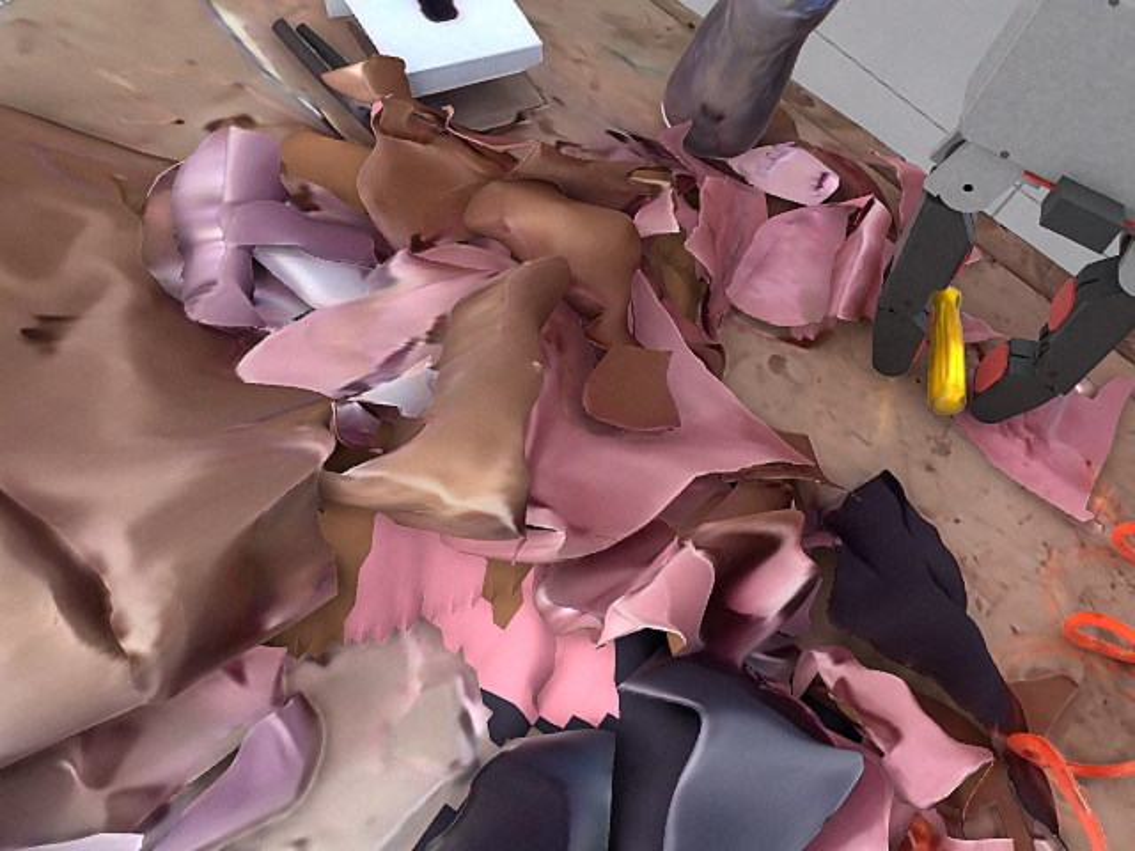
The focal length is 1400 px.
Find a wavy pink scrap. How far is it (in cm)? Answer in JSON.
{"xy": [875, 695], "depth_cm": 76.8}
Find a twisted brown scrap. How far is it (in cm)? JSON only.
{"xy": [571, 226], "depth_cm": 84.0}
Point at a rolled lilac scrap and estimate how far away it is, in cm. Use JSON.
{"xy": [252, 210], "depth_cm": 78.4}
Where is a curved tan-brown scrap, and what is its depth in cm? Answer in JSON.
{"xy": [465, 421], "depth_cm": 69.6}
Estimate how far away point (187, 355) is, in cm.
71.3
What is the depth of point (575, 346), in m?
0.858
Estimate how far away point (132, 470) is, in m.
0.651
